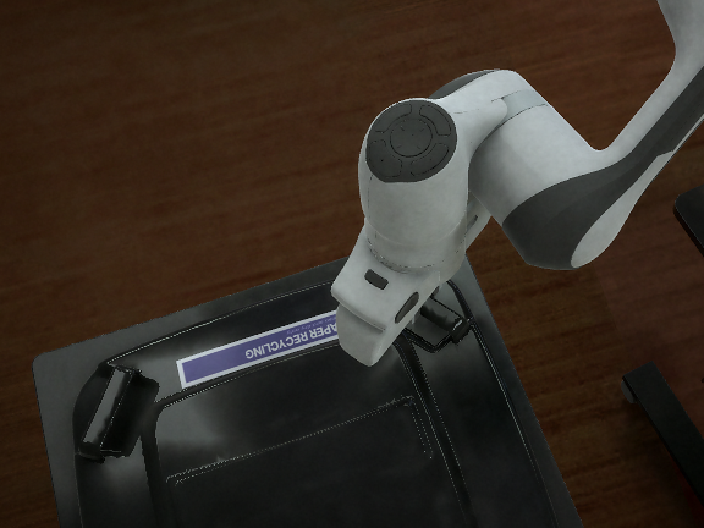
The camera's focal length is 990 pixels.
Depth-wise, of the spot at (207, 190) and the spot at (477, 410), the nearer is the spot at (477, 410).
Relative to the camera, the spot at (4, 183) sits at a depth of 2.4 meters.
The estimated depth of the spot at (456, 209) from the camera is 0.8 meters.
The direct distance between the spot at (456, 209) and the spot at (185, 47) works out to 1.9 meters.
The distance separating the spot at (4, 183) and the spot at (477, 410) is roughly 1.7 meters.
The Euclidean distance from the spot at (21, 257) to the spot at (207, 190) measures 0.4 meters.
